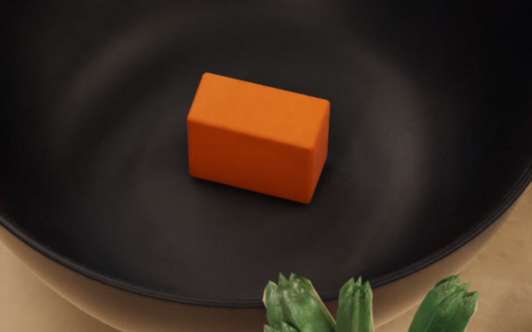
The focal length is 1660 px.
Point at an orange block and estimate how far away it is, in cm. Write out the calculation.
Pixel: (264, 138)
Edges: (187, 122), (326, 154)
Size in pixels = sqrt((326 - 187)**2 + (154 - 122)**2) = 143 px
Real size ~ 4.3 cm
Depth = focal length * real size / size in pixels = 1660 * 4.3 / 143 = 49.9 cm
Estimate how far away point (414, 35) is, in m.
0.50
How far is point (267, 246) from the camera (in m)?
0.47
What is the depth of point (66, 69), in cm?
49.6
